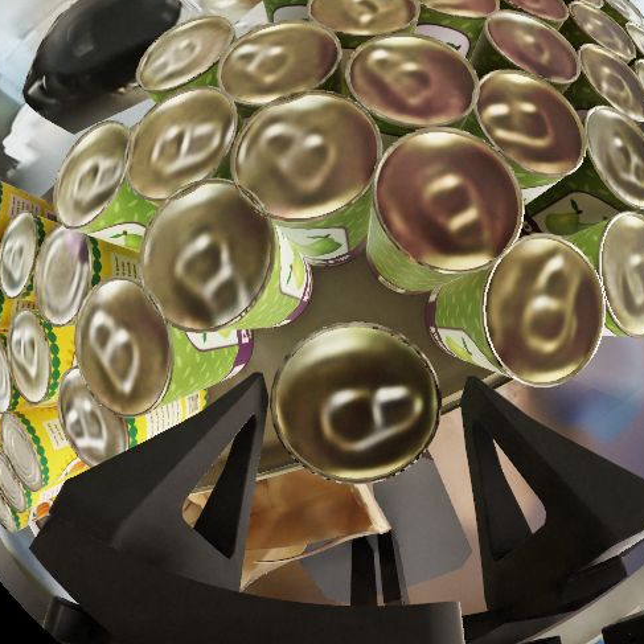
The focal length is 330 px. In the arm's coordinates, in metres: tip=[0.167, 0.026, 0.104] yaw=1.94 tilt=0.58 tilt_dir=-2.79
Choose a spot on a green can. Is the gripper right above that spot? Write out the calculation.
Green can: at (191, 270)
Going straight down, the gripper lands at: (362, 358)
Offset right in the image ≈ -0.063 m
Offset up in the image ≈ 0.039 m
Image right, in the arm's axes = (cos(yaw), sin(yaw)) = (cos(1.94), sin(1.94)) = (-0.361, 0.933)
Image up, in the arm's axes = (-sin(yaw), cos(yaw)) = (-0.933, -0.361)
Move = offset right × image right + offset up × image up = -0.063 × (-0.361, 0.933) + 0.039 × (-0.933, -0.361) = (-0.014, -0.073) m
Target = tip + move = (0.167, 0.026) + (-0.014, -0.073) = (0.153, -0.047) m
Distance to move = √((-0.014)² + (-0.073)²) = 0.074 m
Lined up (within 0.02 m)? 0.074 ≥ 0.02, so no
